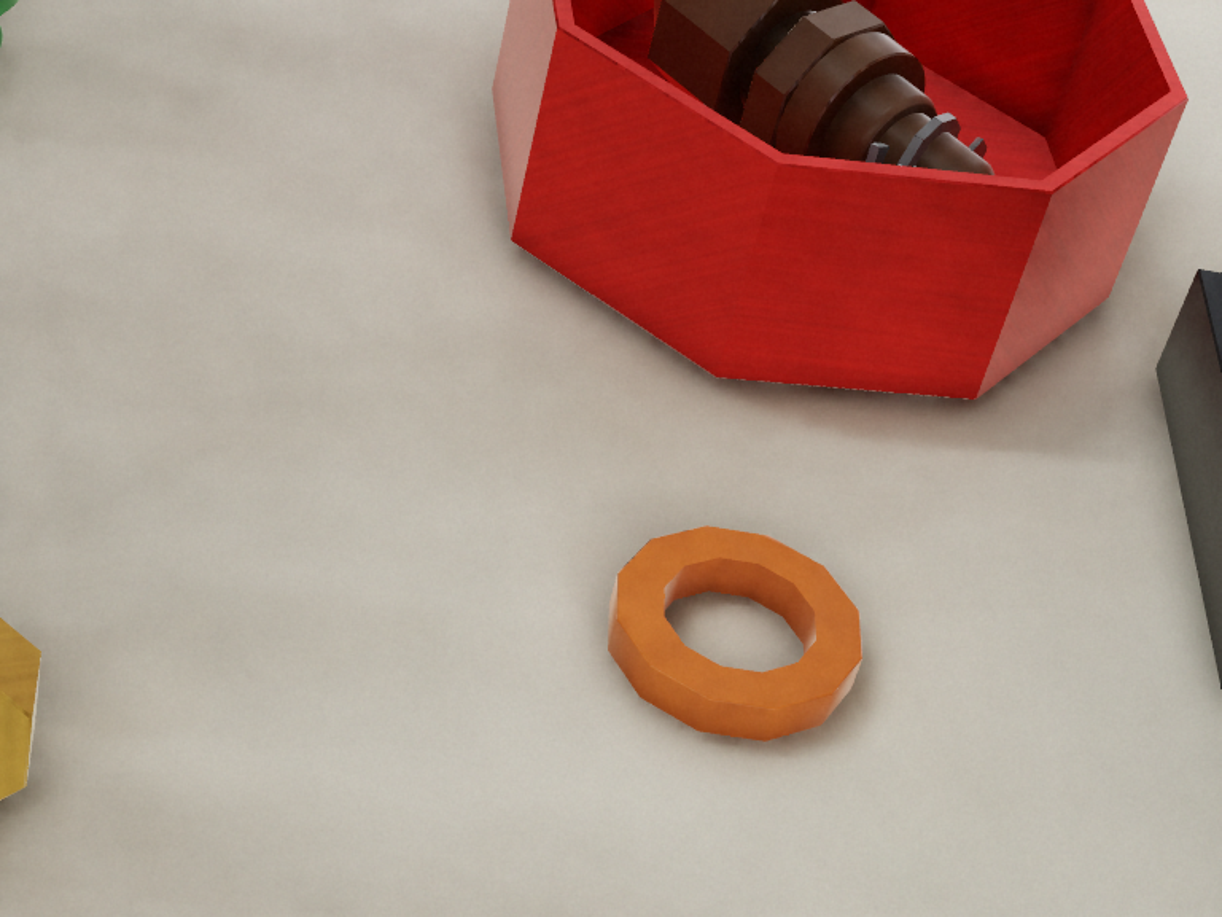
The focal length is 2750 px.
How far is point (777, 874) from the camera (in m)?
0.318
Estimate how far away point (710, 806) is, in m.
0.324
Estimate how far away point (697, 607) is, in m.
0.349
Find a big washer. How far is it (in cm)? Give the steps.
Position in the image: (716, 564)
Edge pixels: (609, 613), (862, 653)
Apparent span = √((862 − 609)² + (653 − 613)²) = 256 px
True span ≈ 3.2 cm
Depth = focal length × true span ÷ apparent span = 2750 × 3.2 ÷ 256 = 34.4 cm
